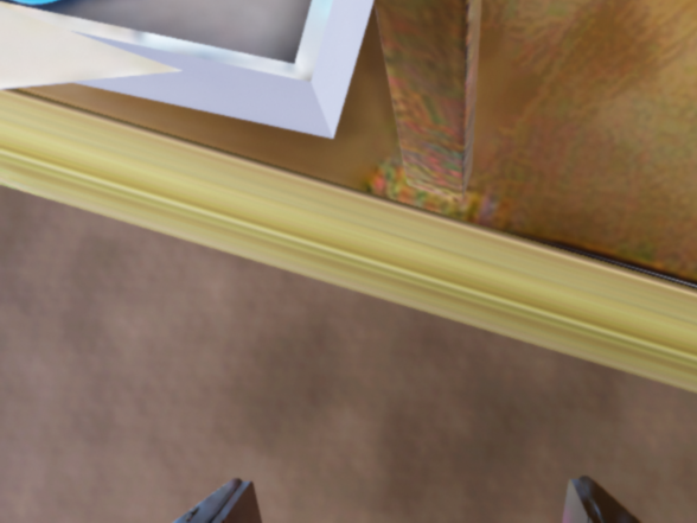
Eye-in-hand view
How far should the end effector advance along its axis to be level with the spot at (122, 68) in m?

Approx. 0.191 m.

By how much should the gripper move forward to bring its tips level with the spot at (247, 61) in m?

Approx. 0.193 m.

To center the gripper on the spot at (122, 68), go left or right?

Left.

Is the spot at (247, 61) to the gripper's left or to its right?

Left.

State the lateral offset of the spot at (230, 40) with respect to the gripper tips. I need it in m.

Left: 0.074 m.

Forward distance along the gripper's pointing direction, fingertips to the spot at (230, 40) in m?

Approx. 0.253 m.

